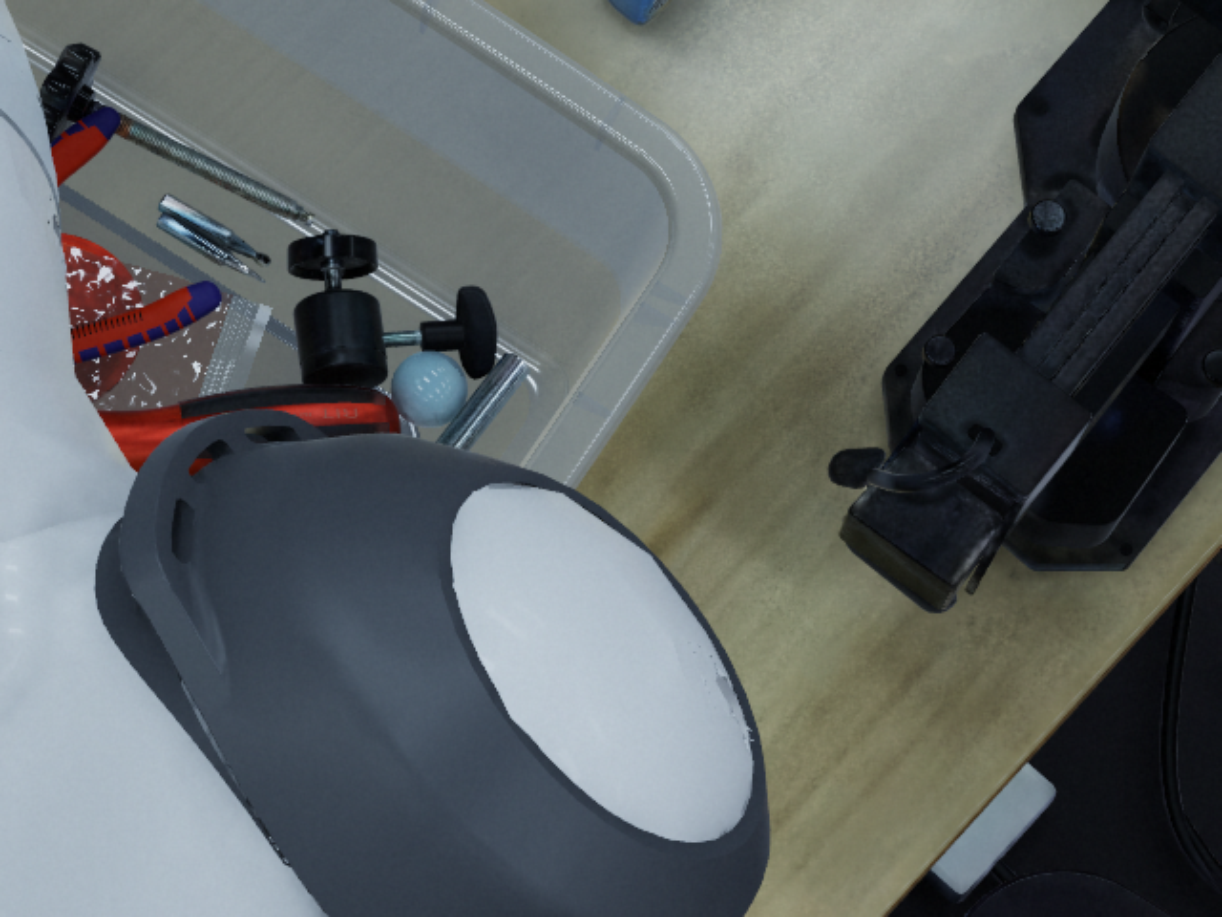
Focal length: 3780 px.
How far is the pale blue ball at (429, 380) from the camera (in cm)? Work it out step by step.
True span ≈ 2.4 cm
Opposite edges: (429, 351), (429, 427)
Span in the image = 427 - 351 = 76 px
Distance from the camera = focal length × true span / span in the image = 3780 × 2.4 / 76 = 119.4 cm
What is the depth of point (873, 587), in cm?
122.3
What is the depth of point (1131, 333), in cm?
117.3
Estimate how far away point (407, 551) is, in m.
0.58
